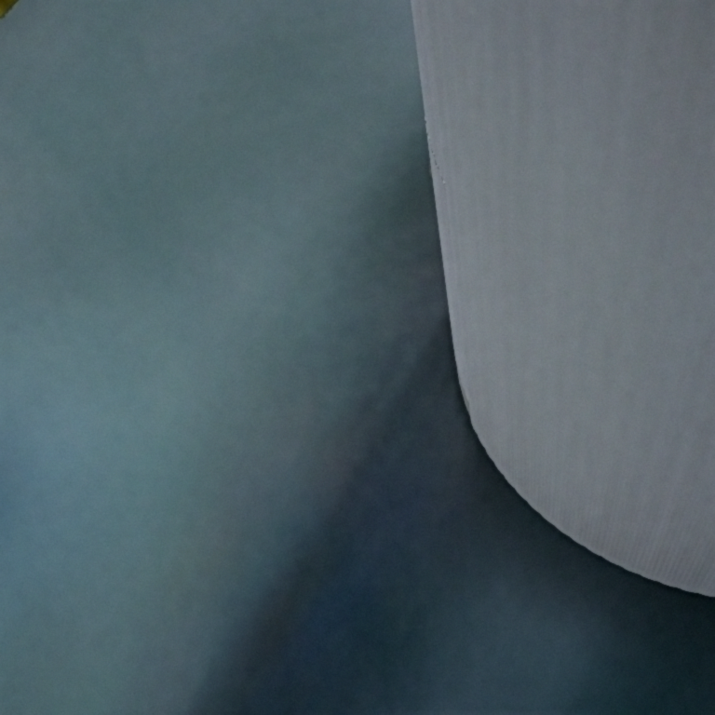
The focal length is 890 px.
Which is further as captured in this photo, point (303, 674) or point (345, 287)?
point (345, 287)

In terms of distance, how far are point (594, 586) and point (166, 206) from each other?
0.513 metres

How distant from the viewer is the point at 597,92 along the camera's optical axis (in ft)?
0.952

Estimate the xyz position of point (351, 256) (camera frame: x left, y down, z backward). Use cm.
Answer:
(0.5, -8.8, -77.7)

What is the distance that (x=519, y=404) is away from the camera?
0.522 meters

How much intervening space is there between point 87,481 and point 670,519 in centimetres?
42.6

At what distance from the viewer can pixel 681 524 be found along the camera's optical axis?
503mm

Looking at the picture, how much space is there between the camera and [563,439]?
50.4 centimetres

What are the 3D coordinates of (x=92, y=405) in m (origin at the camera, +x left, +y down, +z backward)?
(0.216, 0.039, -0.723)

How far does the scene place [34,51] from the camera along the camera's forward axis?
1.000 metres

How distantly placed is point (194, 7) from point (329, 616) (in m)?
0.723

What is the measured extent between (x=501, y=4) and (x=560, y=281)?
129mm

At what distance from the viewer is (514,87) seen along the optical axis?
12.73 inches

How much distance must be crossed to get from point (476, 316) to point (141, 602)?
31.8cm

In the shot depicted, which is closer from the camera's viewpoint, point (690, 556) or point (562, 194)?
point (562, 194)

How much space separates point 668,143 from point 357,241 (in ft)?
1.675

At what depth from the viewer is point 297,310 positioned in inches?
29.57

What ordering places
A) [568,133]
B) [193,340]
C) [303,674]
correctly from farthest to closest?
[193,340], [303,674], [568,133]

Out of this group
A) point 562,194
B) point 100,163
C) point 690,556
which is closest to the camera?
point 562,194

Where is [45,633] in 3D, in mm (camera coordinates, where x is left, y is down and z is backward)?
(218, 193, -621)

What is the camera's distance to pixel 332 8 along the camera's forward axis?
97.7cm

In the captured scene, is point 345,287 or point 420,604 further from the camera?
point 345,287

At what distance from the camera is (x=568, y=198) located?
342mm
